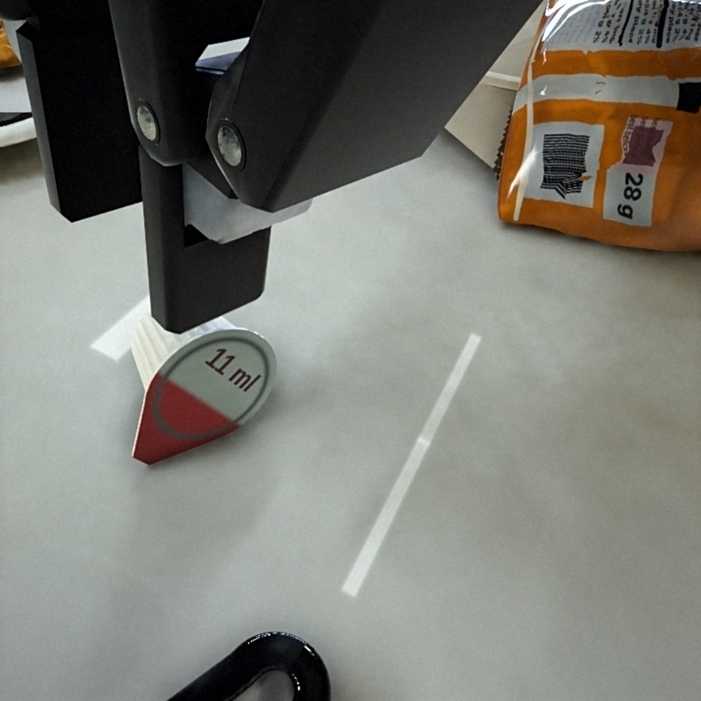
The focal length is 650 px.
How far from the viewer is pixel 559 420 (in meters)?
0.204

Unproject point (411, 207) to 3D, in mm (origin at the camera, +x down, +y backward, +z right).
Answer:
(-60, -271, 25)

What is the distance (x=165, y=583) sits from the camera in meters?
0.149

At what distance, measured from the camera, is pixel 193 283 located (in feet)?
0.365

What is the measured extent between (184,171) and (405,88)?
0.040 meters

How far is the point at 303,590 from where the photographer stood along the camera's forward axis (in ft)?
0.503

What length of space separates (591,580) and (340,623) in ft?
0.223

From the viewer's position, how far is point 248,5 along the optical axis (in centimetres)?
8.0

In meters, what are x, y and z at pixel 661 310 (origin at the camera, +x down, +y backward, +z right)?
(-0.016, -0.252, 0.122)

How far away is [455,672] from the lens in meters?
0.147

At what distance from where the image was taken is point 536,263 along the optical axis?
259 millimetres

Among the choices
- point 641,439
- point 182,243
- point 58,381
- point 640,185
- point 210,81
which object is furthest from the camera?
point 640,185

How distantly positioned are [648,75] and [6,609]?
0.296 m

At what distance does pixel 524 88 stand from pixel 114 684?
0.273m

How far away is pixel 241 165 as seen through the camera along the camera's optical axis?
72 millimetres

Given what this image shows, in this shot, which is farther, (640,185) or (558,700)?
(640,185)

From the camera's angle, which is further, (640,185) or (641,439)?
(640,185)
